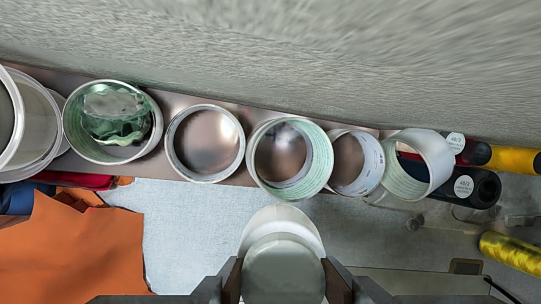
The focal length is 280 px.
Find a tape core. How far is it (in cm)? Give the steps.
Pixel: (297, 192)
Opposite edges: (264, 123), (317, 192)
Size in pixels = √((317 − 264)² + (192 − 123)²) = 87 px
Actual size ≈ 8.4 cm
Distance from the camera = focal length × actual size ÷ size in pixels = 280 × 8.4 ÷ 87 = 27.0 cm
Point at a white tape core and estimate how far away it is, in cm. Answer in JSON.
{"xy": [376, 165], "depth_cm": 34.8}
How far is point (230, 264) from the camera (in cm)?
13.1
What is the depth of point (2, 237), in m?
0.294
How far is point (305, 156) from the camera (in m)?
0.359
